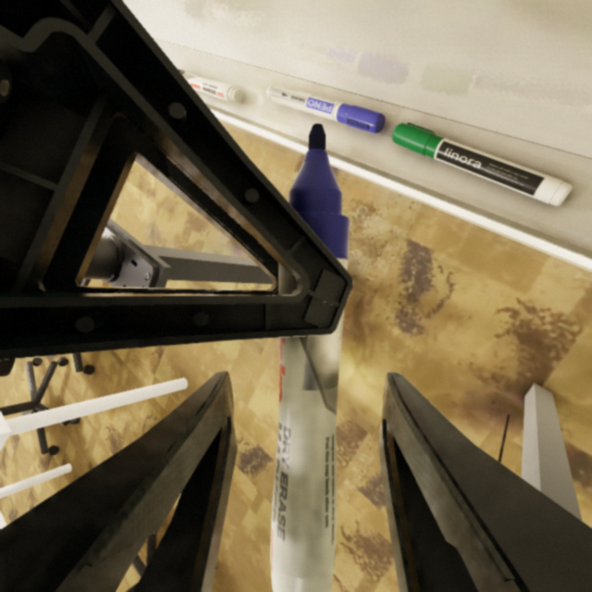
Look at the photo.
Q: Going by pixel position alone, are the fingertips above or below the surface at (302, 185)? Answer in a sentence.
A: In the picture, the fingertips are below the surface at (302, 185).
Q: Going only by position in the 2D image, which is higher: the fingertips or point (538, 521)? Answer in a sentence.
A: In the 2D image, the fingertips appear higher than point (538, 521).
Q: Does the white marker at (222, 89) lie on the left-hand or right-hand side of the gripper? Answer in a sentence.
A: Relative to my fingers, the white marker at (222, 89) is on my left.
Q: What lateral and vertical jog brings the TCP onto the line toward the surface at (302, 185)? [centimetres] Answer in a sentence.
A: Getting the TCP in line with the surface at (302, 185) takes 0.1 centimetres to the left and 5.4 centimetres up.
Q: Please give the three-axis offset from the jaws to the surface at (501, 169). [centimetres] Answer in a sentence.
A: From the current fingertip position, the surface at (501, 169) is reached by moving 13.5 centimetres to the right, 2.3 centimetres up and 19.4 centimetres forward.
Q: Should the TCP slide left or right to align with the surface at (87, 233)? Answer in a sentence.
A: To bring the tool in line with the surface at (87, 233), nudge it left.
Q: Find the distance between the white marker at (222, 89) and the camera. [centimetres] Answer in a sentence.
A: In camera coordinates, the white marker at (222, 89) has a depth of 39.7 centimetres.
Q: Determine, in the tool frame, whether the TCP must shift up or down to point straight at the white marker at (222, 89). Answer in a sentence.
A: In the tool frame, the vertical direction toward the white marker at (222, 89) is up.
